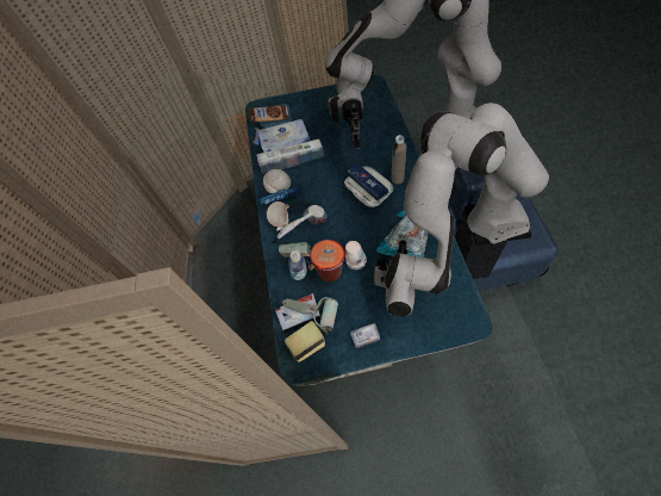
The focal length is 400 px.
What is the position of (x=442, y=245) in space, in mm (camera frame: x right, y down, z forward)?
(301, -8, 1039)

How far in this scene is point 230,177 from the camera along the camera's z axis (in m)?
2.509

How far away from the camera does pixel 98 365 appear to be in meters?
0.513

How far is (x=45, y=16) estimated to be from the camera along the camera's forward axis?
1358mm

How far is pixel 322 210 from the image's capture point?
1535mm

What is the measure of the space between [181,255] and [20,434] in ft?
5.529

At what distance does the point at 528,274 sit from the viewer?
6.181 feet

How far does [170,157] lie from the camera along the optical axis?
2.048 metres

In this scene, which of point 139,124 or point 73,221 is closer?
point 73,221

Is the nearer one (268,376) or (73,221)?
(268,376)

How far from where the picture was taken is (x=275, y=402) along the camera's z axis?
0.853 meters

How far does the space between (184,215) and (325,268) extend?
130.3 centimetres

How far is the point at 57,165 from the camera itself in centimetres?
140.1

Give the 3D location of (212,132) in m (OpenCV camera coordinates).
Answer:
(-0.639, -0.631, 2.213)

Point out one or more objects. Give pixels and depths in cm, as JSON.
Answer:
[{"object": "roller", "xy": [330, 314], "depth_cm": 131.5}, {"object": "yellow sponge-like box", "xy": [311, 335], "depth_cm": 126.1}, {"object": "dark blue box", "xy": [359, 178], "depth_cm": 151.6}, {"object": "tissue pack", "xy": [300, 135], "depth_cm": 167.8}]

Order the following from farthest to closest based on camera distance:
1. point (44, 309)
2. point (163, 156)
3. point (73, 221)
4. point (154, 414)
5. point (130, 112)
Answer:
point (163, 156) → point (130, 112) → point (73, 221) → point (154, 414) → point (44, 309)

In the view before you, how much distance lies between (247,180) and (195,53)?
35.13 inches

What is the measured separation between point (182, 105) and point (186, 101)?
0.088 feet
